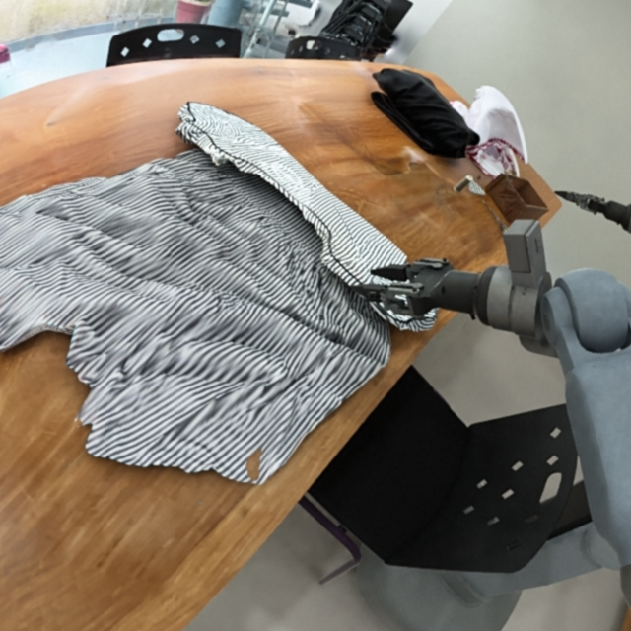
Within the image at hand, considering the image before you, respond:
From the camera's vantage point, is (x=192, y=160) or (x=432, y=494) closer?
(x=192, y=160)

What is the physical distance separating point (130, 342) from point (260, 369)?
0.16 metres

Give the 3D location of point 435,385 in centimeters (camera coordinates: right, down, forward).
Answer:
(51.6, 30.1, 164.3)

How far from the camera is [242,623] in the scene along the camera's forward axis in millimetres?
872

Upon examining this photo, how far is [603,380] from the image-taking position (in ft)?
0.86

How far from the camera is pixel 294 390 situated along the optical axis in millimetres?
478

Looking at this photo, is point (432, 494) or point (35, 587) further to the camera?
point (432, 494)

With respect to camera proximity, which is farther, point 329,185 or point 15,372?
point 329,185

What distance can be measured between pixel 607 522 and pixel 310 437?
0.35 meters

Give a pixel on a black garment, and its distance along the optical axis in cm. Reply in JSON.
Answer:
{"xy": [427, 127], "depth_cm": 103.2}

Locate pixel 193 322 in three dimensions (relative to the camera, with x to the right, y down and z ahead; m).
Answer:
(-0.141, 0.006, 0.450)

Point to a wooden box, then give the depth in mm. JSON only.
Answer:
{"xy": [513, 192], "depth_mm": 1043}

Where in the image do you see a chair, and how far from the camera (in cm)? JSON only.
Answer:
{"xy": [392, 485], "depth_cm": 80.2}

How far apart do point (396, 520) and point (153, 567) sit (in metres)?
0.59

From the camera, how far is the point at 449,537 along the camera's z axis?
0.68 meters

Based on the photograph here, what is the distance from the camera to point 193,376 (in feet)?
1.45

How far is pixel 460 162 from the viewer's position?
3.788ft

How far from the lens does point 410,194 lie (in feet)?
2.90

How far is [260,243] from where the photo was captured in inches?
22.88

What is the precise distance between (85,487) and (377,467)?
628 millimetres
